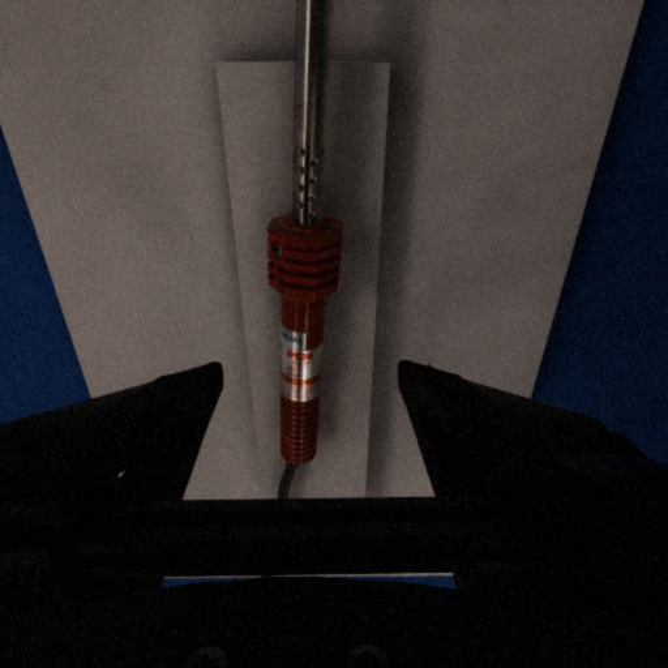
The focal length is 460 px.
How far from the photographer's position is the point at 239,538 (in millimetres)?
83

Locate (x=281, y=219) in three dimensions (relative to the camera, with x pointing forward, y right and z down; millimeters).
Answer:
(153, -18, -38)

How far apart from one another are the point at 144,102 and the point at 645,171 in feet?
0.659

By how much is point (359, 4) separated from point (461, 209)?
0.259ft

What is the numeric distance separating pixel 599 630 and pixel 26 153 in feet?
0.699

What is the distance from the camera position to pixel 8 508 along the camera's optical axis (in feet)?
0.256

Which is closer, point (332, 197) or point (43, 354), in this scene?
point (332, 197)

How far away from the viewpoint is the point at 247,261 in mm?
176

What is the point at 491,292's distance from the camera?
20.3cm

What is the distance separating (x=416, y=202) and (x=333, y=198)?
1.47 inches

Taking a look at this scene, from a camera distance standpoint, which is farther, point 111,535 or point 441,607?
point 111,535

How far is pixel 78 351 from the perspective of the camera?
0.215 meters

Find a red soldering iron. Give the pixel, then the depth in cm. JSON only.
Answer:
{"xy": [298, 279], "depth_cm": 15.3}

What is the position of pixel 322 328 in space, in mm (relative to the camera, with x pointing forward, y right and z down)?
(174, -4, -2)

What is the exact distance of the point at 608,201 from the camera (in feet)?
0.658

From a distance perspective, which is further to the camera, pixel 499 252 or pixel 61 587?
pixel 499 252

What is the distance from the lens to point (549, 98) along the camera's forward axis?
0.164 m

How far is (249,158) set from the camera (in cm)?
15.7
